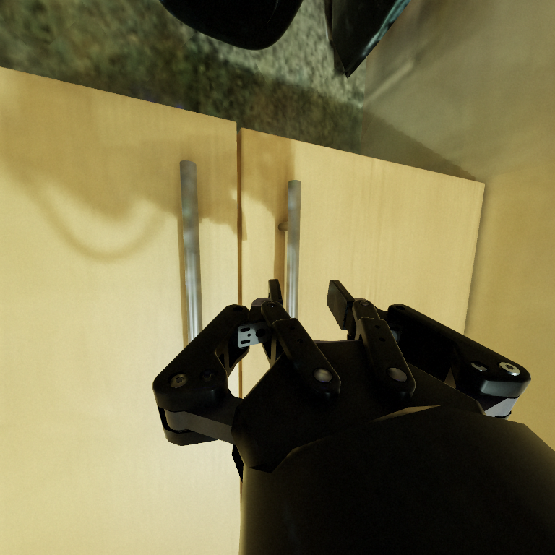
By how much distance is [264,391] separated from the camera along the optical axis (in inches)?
2.93

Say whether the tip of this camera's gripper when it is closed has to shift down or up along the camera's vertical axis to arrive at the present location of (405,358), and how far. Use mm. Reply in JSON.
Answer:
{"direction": "down", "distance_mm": 34}

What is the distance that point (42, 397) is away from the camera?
0.174m

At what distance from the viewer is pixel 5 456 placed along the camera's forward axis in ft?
0.556

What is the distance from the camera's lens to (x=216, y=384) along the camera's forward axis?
0.073 metres

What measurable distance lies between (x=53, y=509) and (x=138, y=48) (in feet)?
2.116

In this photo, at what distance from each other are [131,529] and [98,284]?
0.242 meters

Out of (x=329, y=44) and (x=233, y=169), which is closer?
(x=233, y=169)

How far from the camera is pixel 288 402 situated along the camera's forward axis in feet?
0.231

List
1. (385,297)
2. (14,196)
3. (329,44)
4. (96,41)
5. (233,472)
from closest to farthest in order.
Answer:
(14,196) < (233,472) < (385,297) < (96,41) < (329,44)

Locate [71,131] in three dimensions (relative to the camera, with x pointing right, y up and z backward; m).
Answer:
(-0.149, 0.105, -0.159)

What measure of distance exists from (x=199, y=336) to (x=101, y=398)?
0.170 meters

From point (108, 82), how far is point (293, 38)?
0.401 metres

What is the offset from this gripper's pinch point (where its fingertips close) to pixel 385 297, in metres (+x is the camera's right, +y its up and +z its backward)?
(0.131, -0.018, -0.134)

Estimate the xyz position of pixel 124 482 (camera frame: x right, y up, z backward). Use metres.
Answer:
(-0.143, -0.192, -0.206)

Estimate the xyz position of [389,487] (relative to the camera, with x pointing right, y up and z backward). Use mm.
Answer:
(16, -31, -33)

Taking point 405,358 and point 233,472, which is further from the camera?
point 233,472

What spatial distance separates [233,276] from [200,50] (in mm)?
504

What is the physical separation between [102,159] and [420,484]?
0.238 m

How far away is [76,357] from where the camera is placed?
17.9cm

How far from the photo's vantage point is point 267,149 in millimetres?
216

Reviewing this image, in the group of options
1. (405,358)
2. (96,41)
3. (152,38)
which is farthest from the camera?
(152,38)

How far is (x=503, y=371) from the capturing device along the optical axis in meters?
0.082

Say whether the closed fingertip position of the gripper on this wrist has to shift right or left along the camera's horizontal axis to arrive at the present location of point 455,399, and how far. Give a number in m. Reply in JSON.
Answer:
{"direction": "right", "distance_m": 0.040}

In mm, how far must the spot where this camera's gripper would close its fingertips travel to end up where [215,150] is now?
147

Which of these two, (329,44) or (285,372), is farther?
(329,44)

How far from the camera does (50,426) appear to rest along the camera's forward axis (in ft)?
0.584
